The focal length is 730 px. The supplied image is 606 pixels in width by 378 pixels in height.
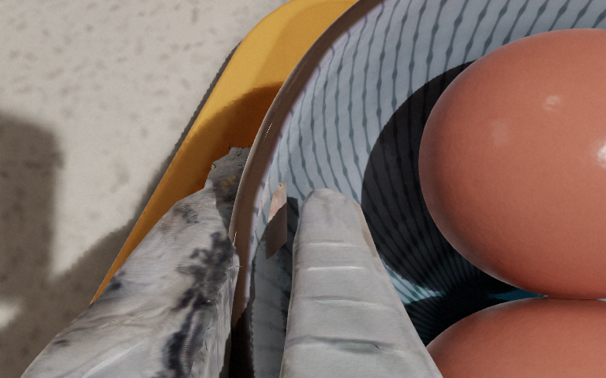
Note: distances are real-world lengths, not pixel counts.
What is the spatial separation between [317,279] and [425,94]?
0.065 meters

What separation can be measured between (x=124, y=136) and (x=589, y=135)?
0.415 ft

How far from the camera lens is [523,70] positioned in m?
0.105

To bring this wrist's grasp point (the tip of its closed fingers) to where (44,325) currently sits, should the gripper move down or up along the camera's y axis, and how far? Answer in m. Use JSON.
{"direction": "down", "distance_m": 0.027}

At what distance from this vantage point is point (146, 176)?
0.189 metres

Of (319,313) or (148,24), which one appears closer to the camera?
(319,313)

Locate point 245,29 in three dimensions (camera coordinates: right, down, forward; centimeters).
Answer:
(-1.6, -4.5, 20.8)

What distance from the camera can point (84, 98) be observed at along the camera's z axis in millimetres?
193

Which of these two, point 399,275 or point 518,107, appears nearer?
point 518,107

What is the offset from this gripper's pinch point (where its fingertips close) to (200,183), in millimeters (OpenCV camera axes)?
(-18, -6, 64)

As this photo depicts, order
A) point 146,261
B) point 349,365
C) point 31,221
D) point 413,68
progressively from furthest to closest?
point 31,221 → point 413,68 → point 146,261 → point 349,365

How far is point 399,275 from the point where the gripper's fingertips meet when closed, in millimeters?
43

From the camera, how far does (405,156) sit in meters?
0.139

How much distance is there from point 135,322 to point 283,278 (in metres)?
0.051

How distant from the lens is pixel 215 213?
9.8 centimetres

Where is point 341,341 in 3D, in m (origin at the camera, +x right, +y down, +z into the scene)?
(0.003, 0.014, 0.066)

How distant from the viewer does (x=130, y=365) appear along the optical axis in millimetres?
63

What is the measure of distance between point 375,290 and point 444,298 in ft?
0.246

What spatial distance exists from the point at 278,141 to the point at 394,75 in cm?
3.9

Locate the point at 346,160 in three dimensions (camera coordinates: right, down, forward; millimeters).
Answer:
(8, -5, 130)

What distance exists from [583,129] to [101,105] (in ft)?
0.433

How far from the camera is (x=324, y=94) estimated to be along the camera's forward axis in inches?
4.35

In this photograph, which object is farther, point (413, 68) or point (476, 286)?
point (476, 286)

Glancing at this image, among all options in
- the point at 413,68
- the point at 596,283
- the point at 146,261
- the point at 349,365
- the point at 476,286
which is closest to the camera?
the point at 349,365

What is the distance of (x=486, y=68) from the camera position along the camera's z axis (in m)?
0.110

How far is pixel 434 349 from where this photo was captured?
11.4 cm

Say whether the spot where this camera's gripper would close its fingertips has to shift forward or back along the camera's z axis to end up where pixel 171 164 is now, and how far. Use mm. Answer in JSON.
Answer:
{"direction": "forward", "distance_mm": 63}
